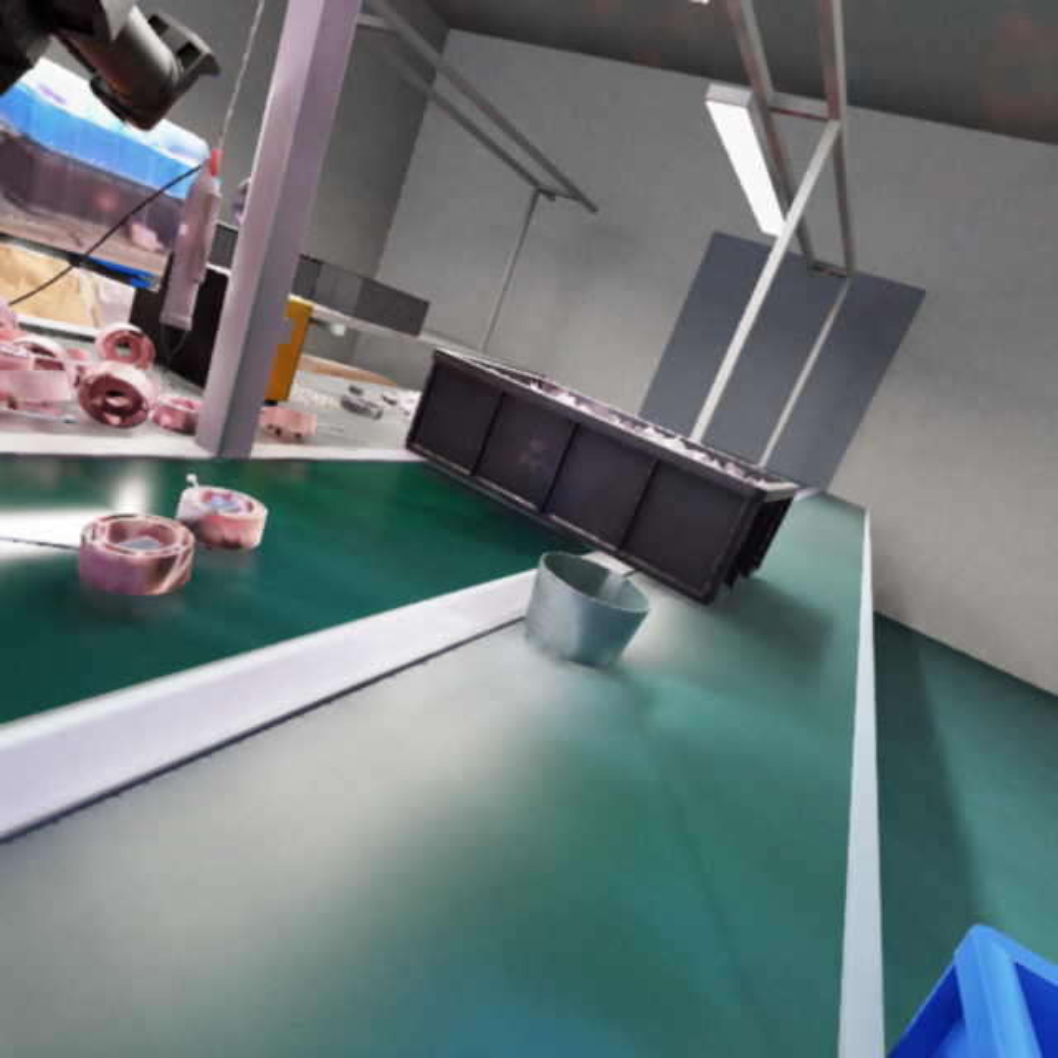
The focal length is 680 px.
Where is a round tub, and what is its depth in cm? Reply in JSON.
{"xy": [584, 605], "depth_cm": 49.2}
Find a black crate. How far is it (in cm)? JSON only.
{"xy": [528, 437], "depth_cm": 87.8}
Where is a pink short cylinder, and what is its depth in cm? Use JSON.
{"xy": [104, 372], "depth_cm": 58.3}
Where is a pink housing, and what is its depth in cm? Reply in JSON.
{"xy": [113, 559], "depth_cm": 36.0}
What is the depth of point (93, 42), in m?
0.62
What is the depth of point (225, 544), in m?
0.46
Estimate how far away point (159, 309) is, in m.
0.86
